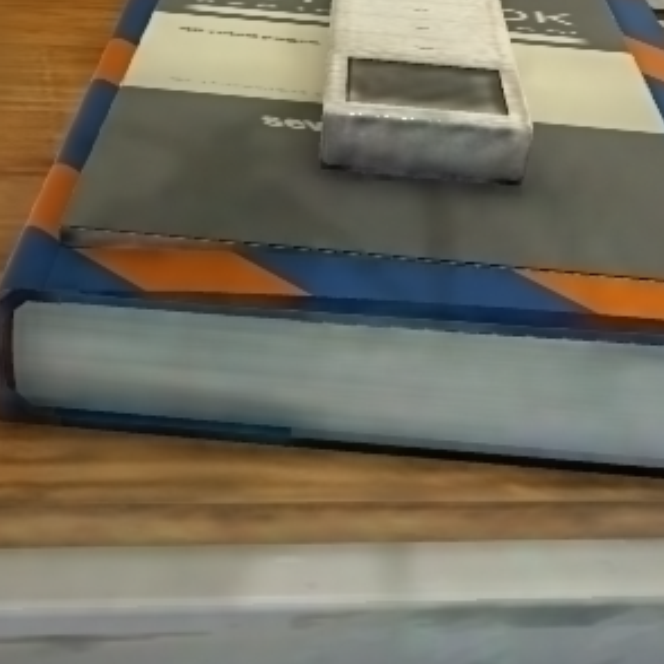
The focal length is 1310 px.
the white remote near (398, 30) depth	32.0 centimeters
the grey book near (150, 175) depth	27.2 centimeters
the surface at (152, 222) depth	25.5 centimeters
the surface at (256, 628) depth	23.5 centimeters
